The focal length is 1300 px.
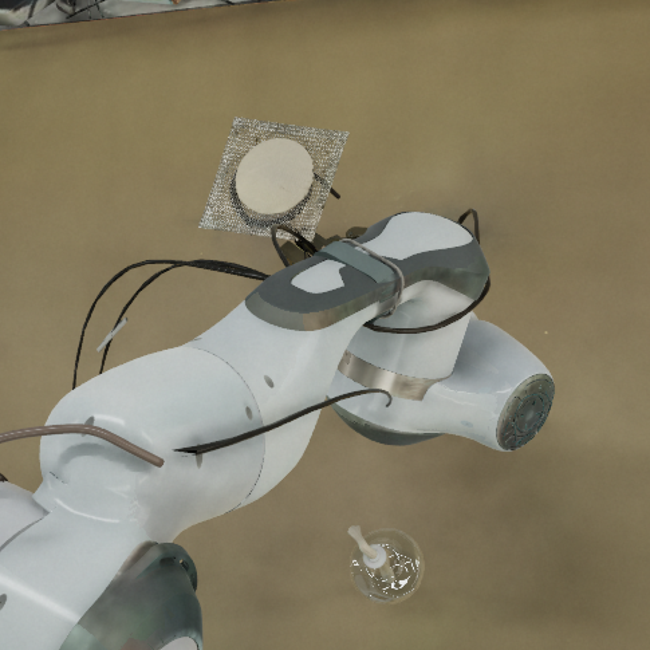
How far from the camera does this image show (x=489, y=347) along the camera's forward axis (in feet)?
3.43

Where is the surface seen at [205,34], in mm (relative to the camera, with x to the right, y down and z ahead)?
(-150, -367, 1633)

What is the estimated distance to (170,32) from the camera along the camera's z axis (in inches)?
64.91

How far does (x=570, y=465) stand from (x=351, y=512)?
232 millimetres

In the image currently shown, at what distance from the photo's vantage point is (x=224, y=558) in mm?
1385

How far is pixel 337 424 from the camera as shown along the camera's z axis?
4.603 ft

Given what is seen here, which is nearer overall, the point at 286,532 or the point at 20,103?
the point at 286,532

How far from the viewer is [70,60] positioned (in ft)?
5.50

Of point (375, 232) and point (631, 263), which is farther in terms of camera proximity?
point (631, 263)

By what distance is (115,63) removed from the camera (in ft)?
5.43

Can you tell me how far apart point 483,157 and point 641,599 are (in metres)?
0.52

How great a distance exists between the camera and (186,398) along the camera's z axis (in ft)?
2.48

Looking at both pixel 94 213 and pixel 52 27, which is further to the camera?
pixel 52 27

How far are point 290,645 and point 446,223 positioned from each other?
54.3cm

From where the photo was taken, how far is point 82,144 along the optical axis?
1.63 m

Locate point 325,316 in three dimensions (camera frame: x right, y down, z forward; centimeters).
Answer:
(0.0, -0.5, 84.9)

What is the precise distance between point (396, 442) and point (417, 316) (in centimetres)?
11.8
